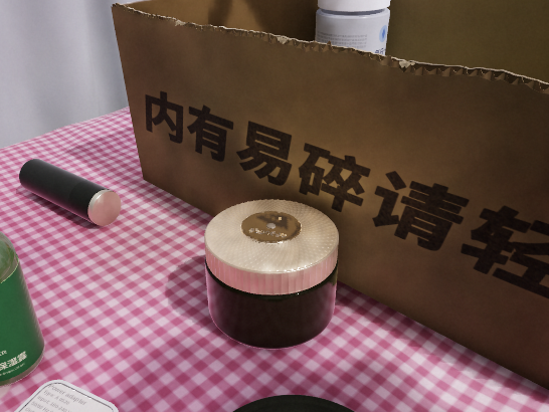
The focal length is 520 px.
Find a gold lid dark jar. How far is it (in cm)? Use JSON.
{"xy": [311, 316], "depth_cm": 20.1}
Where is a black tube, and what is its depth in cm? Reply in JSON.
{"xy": [94, 209], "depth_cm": 28.1}
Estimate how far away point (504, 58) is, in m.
0.34
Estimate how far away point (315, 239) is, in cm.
19.9
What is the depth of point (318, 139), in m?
0.21
